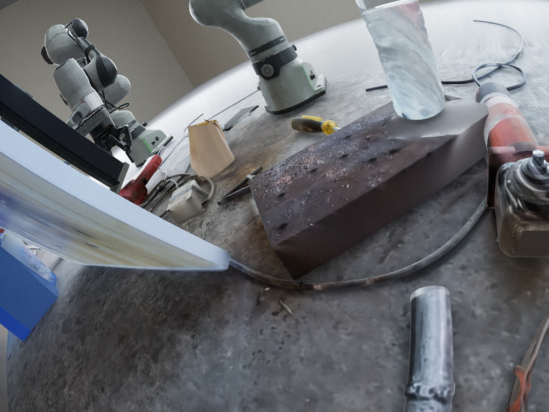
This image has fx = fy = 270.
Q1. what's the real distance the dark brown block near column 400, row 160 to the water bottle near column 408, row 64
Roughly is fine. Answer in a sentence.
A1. The water bottle near column 408, row 64 lies at a distance from the dark brown block near column 400, row 160 of about 4in.

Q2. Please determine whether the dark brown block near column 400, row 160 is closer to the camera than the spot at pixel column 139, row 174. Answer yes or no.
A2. Yes

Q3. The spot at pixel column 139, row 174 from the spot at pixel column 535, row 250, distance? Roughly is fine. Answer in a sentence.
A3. The distance separating the spot at pixel column 139, row 174 and the spot at pixel column 535, row 250 is roughly 32in.

